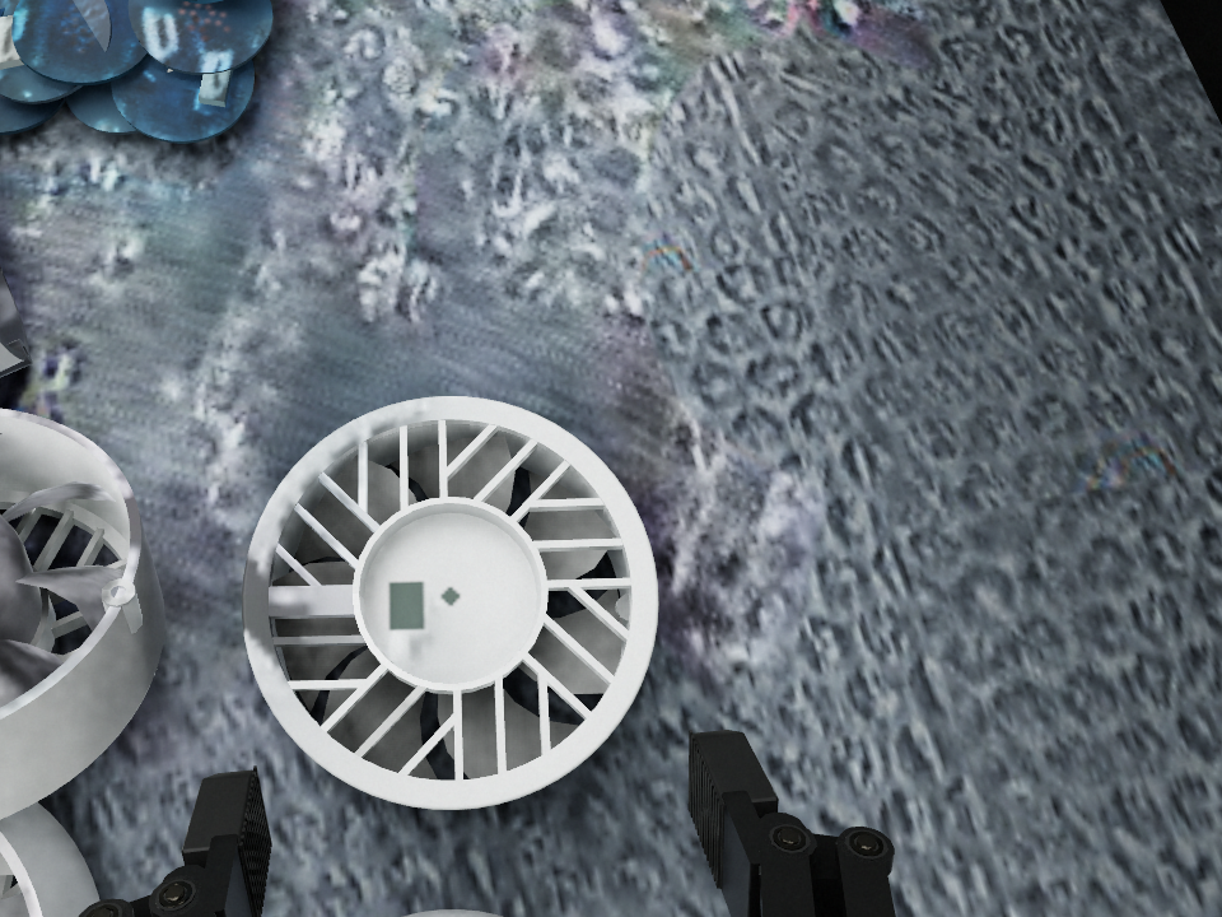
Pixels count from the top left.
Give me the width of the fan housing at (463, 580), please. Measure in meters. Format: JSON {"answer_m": 0.075}
